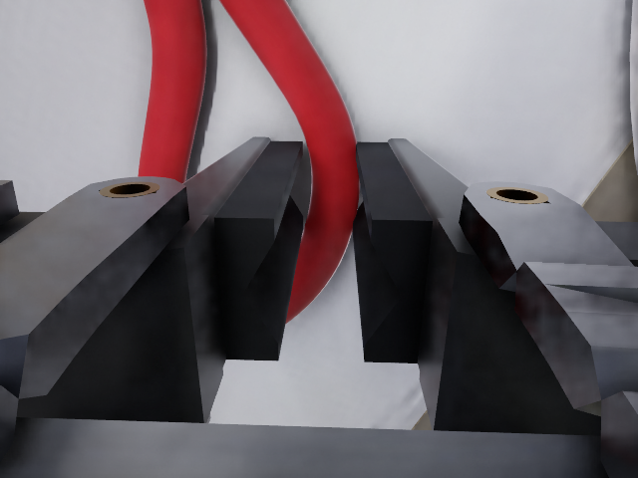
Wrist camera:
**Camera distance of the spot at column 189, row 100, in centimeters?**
I'd estimate 10 cm.

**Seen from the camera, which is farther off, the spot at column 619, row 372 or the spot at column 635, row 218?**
That's the spot at column 635, row 218.

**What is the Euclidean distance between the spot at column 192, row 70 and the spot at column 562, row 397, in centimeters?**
The distance is about 9 cm.

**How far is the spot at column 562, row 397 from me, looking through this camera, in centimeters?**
It's 5 cm away.

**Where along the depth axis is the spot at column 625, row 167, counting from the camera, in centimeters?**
It's 11 cm away.

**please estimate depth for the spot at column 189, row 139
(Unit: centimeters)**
Its depth is about 10 cm.

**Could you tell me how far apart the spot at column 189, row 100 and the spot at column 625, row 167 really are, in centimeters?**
About 10 cm apart.

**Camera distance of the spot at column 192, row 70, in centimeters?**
Roughly 10 cm.

